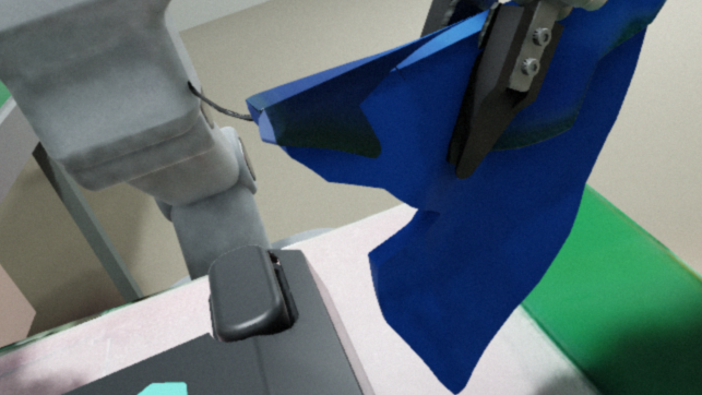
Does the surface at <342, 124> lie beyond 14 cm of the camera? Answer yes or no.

yes

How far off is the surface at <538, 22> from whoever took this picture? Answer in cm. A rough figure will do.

20 cm

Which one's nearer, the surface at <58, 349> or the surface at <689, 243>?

the surface at <58, 349>

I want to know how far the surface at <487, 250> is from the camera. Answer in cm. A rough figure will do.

28 cm

